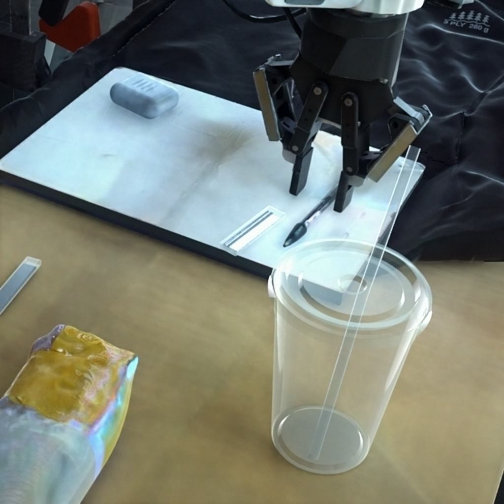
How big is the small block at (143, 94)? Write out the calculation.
Physical span ≈ 5.3 cm
Edges: (116, 82), (172, 108)
Apparent span = √((172 − 116)² + (108 − 82)²) = 62 px
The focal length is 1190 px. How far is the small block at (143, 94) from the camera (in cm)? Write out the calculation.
Depth = focal length × physical span / apparent span = 1190 × 5.3 / 62 = 101.7 cm
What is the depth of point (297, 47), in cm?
116.5
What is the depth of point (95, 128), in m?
1.003
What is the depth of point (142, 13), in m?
1.144
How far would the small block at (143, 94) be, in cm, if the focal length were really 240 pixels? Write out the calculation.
Depth = focal length × physical span / apparent span = 240 × 5.3 / 62 = 20.5 cm
